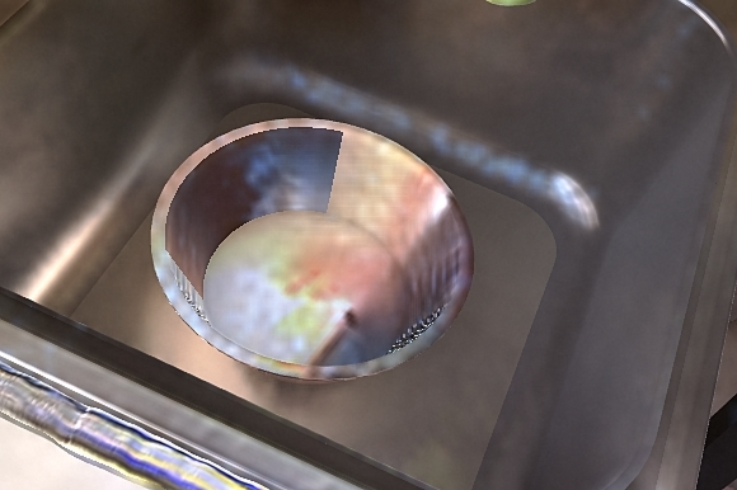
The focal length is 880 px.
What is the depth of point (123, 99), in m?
0.566
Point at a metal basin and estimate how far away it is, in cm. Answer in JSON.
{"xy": [385, 253], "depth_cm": 60.9}
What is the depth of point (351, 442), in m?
0.529
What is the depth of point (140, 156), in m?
0.611
